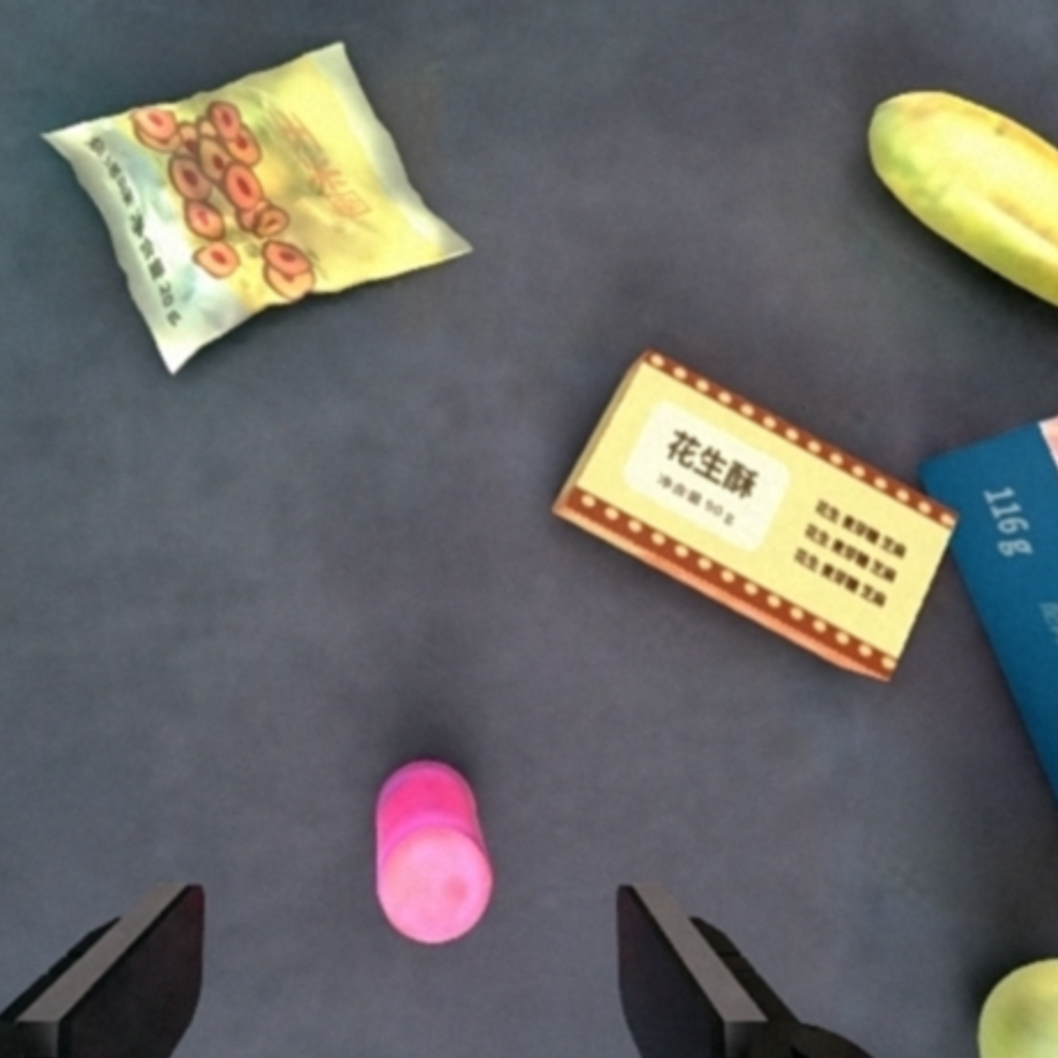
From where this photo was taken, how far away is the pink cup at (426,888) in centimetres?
14.7

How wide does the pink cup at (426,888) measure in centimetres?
2.7

